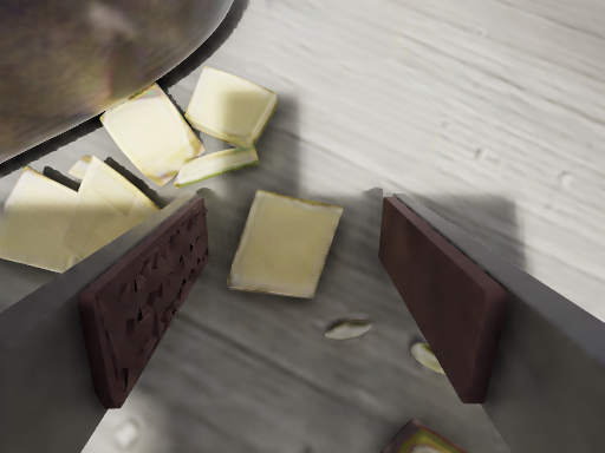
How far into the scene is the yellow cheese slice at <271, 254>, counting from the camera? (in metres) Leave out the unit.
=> 0.101
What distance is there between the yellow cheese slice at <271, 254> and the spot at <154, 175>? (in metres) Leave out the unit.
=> 0.047
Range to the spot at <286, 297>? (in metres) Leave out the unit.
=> 0.105
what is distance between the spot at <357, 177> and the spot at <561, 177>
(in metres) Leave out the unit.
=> 0.074
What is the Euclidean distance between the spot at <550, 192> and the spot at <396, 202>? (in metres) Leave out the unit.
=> 0.070
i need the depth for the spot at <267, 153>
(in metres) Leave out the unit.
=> 0.118
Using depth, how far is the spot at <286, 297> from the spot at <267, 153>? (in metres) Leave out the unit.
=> 0.052
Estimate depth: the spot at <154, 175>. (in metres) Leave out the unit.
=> 0.107
